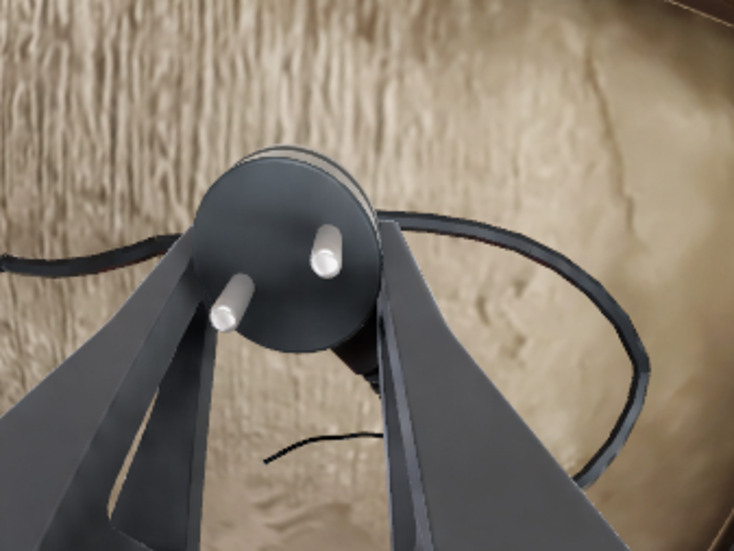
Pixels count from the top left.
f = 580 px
Query: Which is further into the scene, the spot at (713,338) or the black power plug at pixel (292,282)?
Result: the spot at (713,338)
Query: Camera distance of the spot at (480,22)? (Unit: meters) No need to be exact.
Result: 0.20 m
Query: Please tell me the depth of the spot at (33,7) as seen from the camera. (Unit: meters) No need to be exact.
Result: 0.20 m
Query: Would the spot at (360,523) be more than 0.2 m from the camera in this shot? (yes/no)
Result: yes
Query: Judging from the image, how far is the spot at (541,260) from the black power plug at pixel (292,282)? (Unit: meters) No need to be exact.
Result: 0.10 m
Query: What's the 3D distance the spot at (480,22) to the spot at (730,290)? (Unit: meters) No need to be exact.
Result: 0.16 m
